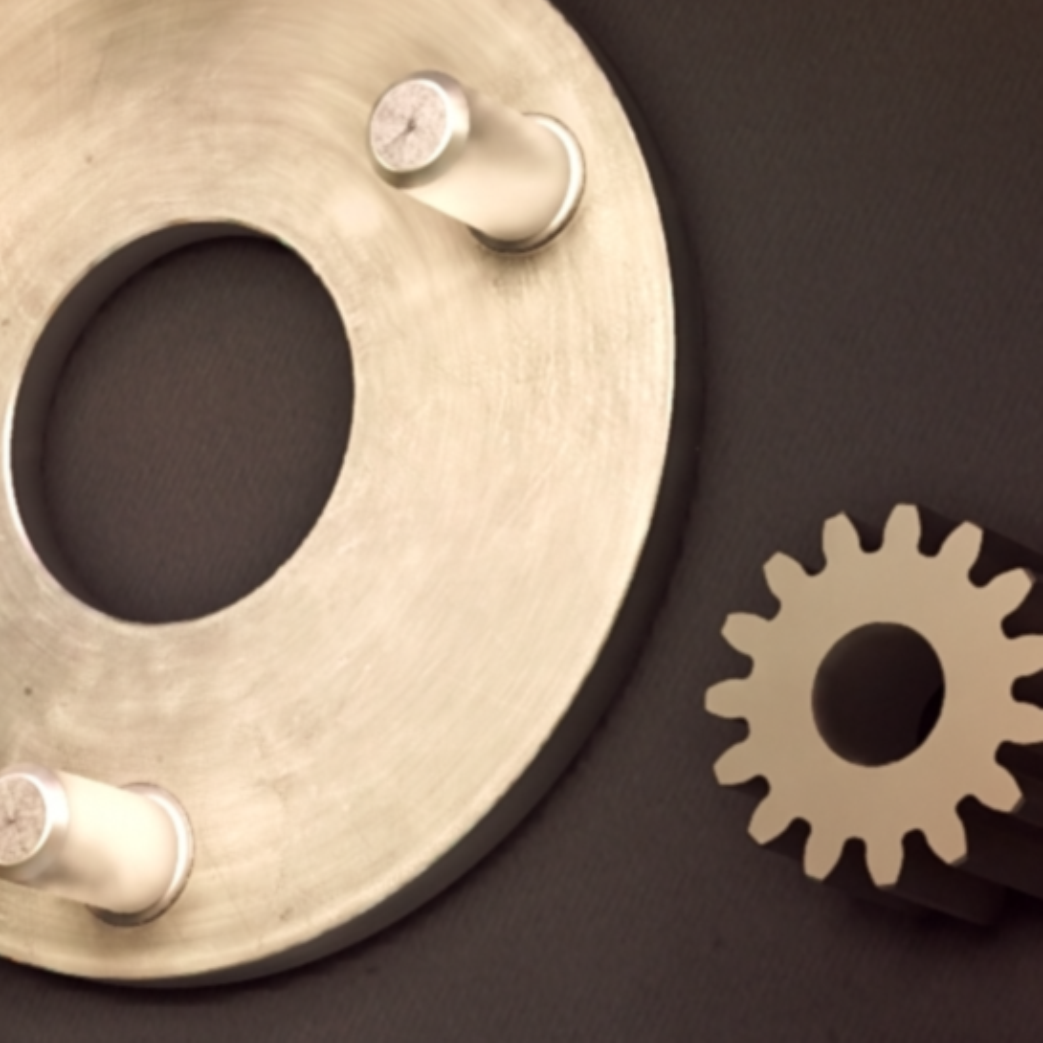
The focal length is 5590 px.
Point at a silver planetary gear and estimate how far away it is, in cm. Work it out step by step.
Location: (923, 812)
Endpoints: (873, 526), (873, 900)
Span in the image = 900 - 526 = 374 px
True span: about 4.1 cm
Depth = focal length * true span / span in the image = 5590 * 4.1 / 374 = 61.3 cm
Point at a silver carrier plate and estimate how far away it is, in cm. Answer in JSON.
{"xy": [291, 798], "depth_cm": 66.0}
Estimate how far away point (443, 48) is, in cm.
67.1
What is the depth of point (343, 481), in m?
0.665
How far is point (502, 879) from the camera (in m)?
0.650
